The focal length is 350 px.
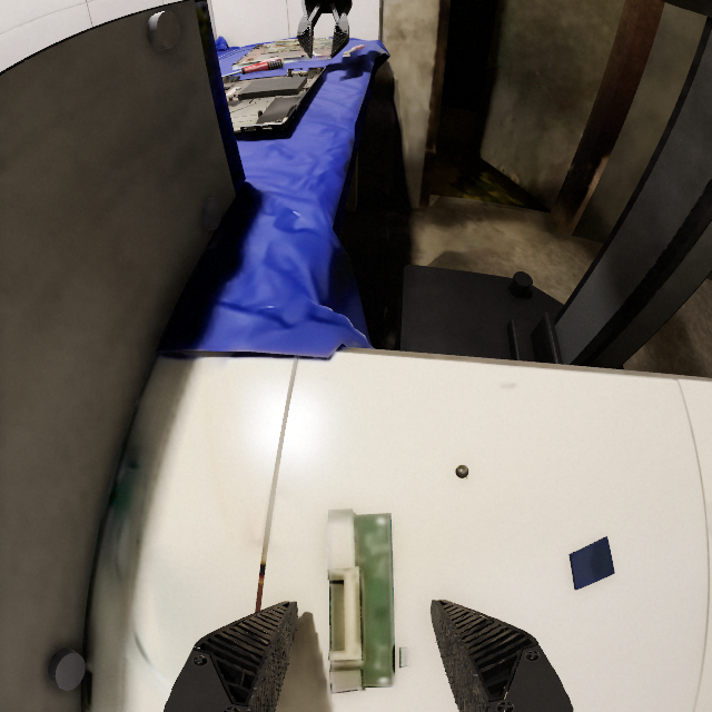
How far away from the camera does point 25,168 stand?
84mm

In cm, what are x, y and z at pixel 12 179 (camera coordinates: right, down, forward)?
(-13.6, -7.0, 7.9)

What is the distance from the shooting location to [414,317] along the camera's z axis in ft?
2.596

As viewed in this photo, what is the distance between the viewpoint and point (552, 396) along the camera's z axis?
19.8cm

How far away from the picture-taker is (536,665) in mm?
69

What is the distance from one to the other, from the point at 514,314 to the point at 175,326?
778 mm

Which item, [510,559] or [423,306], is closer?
[510,559]

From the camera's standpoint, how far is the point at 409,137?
117.0 centimetres

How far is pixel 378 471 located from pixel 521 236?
1.526 m

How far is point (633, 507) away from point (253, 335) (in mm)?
268

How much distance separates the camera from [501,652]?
0.080m

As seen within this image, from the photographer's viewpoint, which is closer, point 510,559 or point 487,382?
point 510,559

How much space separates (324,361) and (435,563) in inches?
5.12

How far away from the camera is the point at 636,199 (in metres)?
0.366

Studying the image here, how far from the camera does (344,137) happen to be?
367 mm

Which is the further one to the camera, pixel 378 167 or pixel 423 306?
pixel 378 167

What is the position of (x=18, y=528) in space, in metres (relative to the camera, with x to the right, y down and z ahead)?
(-0.151, 0.077, 0.092)
